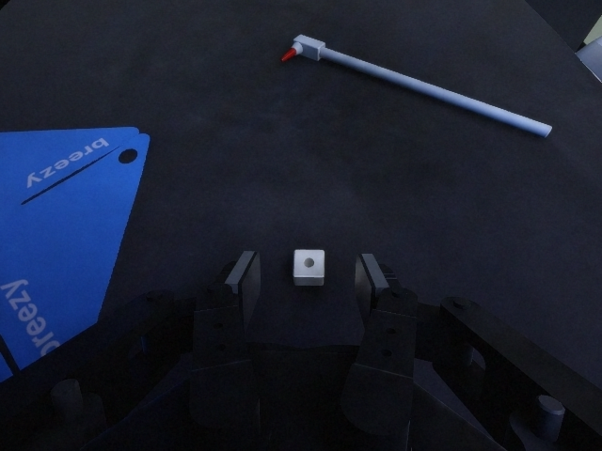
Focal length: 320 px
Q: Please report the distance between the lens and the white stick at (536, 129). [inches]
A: 9.4 inches
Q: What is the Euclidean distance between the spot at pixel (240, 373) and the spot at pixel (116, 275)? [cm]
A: 15.3 centimetres
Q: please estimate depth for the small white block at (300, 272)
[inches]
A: 6.7 inches
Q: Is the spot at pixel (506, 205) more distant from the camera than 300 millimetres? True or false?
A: False
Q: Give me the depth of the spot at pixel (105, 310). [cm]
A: 17.4 centimetres
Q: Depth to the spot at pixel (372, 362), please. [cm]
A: 7.1 centimetres
